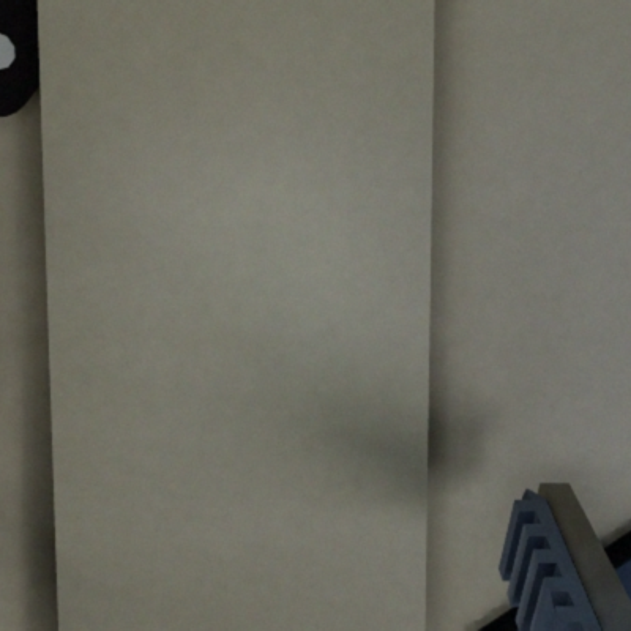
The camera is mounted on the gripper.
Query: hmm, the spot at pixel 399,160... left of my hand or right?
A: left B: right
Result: B
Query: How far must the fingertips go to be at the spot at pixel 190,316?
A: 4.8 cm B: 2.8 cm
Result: B
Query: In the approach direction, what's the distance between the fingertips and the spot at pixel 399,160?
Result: 0.6 cm
